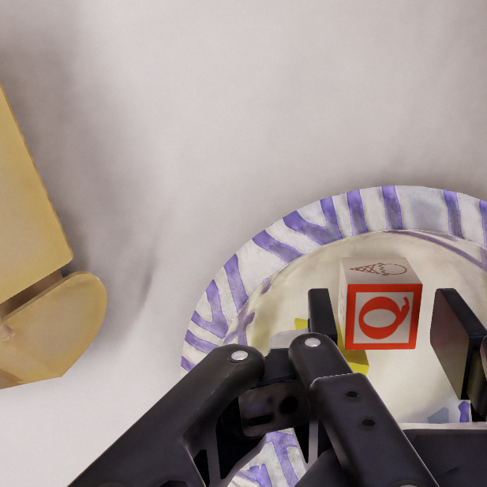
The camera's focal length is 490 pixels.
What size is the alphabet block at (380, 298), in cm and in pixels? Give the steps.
Real size ~ 3.8 cm
Endpoints: (380, 256), (380, 349)
Size in the image = 349 - 256 = 93 px
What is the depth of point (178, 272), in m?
0.200
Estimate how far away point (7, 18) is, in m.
0.160
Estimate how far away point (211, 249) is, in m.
0.196
